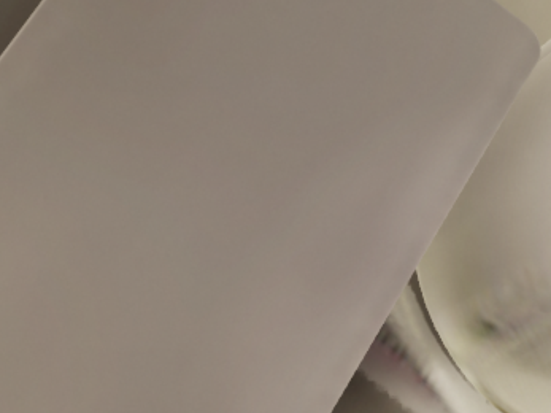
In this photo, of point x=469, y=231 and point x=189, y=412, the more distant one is point x=469, y=231.
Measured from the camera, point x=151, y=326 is 38.0 cm away.
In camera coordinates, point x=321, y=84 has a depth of 40.6 cm.
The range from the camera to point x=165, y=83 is 39.4 cm.
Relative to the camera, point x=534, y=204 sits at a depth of 43.9 cm.
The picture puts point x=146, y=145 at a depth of 38.9 cm.
